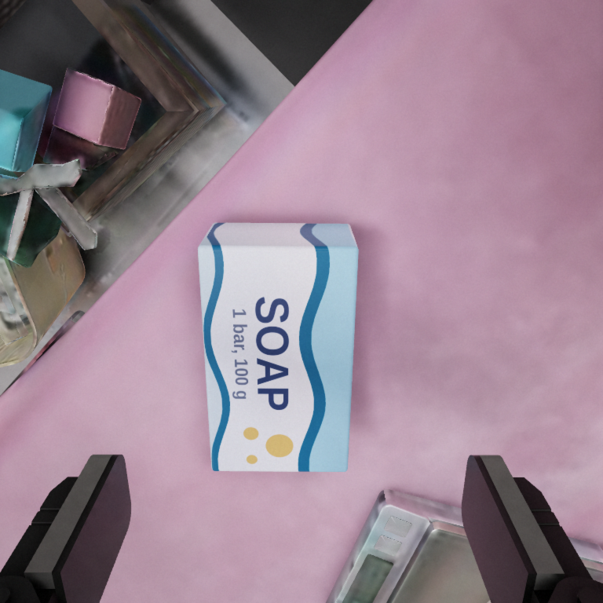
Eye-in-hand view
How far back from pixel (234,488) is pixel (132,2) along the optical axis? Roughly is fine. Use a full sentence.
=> The extra depth of pixel (132,2) over pixel (234,488) is 19 in.
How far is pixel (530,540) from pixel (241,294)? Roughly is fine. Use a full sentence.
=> The 3D distance between pixel (530,540) and pixel (241,294) comes to 5 in.
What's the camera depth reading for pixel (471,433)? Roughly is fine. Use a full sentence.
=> Pixel (471,433) sits 10 in from the camera.
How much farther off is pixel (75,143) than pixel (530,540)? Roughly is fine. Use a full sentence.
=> The distance from the camera to pixel (75,143) minus the distance to pixel (530,540) comes out to 23 in.
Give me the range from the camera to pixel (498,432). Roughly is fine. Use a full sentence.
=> In camera coordinates, pixel (498,432) has a depth of 10 in.
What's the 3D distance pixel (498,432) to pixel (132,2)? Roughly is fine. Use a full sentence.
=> A string stretched from pixel (498,432) to pixel (132,2) would measure 30 in.
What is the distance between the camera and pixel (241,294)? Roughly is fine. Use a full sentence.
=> The depth of pixel (241,294) is 8 in.
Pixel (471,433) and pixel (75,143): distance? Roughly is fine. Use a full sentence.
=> The straight-line distance between pixel (471,433) and pixel (75,143) is 25 in.
